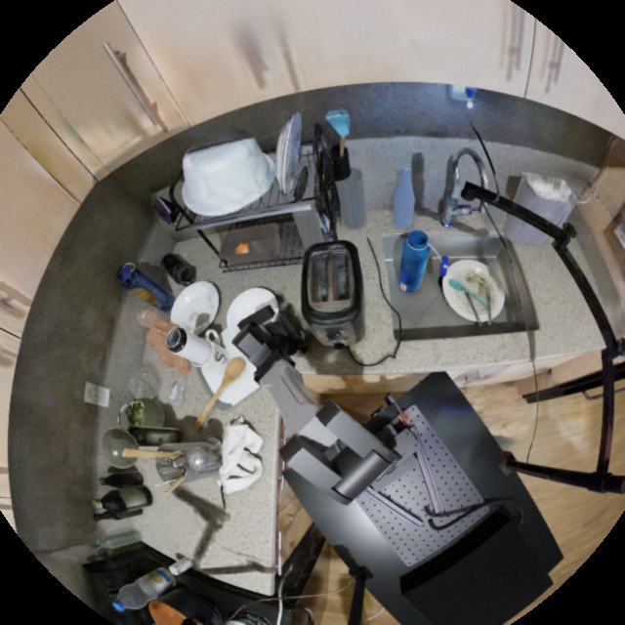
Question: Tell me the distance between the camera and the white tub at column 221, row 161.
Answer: Around 0.485 m.

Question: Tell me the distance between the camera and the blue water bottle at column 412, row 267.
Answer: Around 0.767 m.

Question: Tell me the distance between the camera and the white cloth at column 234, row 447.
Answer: Around 0.637 m.

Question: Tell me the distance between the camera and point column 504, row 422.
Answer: Around 1.206 m.

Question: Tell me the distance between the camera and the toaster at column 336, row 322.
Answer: Around 0.568 m.

